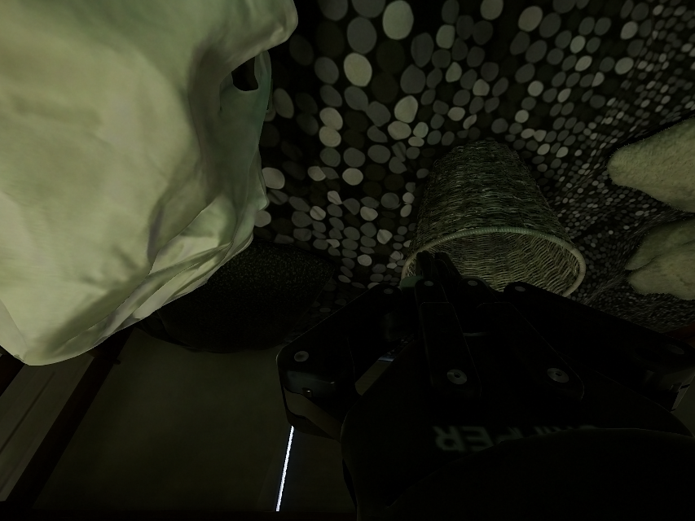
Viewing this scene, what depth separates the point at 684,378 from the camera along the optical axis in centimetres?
7.2

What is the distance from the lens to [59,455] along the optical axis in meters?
1.145

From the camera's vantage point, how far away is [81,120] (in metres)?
0.140

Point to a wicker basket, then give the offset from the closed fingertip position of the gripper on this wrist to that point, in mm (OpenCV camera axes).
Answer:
(504, 167), offset (219, -162, 293)

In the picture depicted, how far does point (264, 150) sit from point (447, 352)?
61.2 cm

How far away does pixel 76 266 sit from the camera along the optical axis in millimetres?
167

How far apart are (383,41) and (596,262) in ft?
2.336

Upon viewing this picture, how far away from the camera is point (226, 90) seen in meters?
0.271

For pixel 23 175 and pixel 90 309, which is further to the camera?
pixel 90 309

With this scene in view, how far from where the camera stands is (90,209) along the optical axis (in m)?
0.158

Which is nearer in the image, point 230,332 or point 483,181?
point 483,181

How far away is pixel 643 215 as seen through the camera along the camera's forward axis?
1.921ft

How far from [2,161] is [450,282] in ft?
0.665

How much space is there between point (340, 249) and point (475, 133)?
45.5 centimetres

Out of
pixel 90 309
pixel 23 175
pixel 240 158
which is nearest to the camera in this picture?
pixel 23 175

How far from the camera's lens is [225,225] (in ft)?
0.794

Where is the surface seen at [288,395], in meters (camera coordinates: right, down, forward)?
(-0.016, 0.040, 0.087)

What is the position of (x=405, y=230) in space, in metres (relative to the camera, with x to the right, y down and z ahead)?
(0.158, -0.078, 0.739)
